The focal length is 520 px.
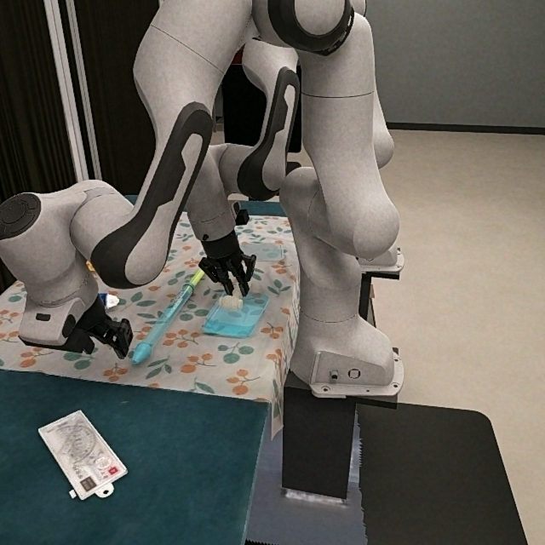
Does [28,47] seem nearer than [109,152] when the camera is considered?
Yes

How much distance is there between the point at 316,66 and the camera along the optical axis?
2.372ft

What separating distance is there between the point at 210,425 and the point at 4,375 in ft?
1.45

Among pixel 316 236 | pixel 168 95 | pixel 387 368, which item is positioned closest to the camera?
pixel 168 95

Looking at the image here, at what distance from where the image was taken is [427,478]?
1.48m

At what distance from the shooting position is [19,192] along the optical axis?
175.1 centimetres

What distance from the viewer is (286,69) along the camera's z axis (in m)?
0.98

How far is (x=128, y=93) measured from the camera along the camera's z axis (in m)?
2.45

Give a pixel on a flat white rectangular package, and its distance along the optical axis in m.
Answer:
(75, 444), 0.848 m

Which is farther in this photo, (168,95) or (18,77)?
(18,77)

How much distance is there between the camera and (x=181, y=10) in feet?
2.02

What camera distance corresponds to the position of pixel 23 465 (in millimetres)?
822

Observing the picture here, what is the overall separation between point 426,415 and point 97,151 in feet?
5.94

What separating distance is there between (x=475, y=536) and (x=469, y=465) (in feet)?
0.78

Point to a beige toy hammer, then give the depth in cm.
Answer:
[229, 301], 111.0 cm

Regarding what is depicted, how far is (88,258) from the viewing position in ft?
2.21

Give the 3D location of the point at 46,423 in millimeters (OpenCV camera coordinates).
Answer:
(-396, 265, 902)

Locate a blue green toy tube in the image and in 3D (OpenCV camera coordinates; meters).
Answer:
(146,349), at (-0.256, 0.157, 1.049)

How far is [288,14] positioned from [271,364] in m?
0.66

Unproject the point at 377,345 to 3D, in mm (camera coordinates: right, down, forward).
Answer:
(195, 135, 958)
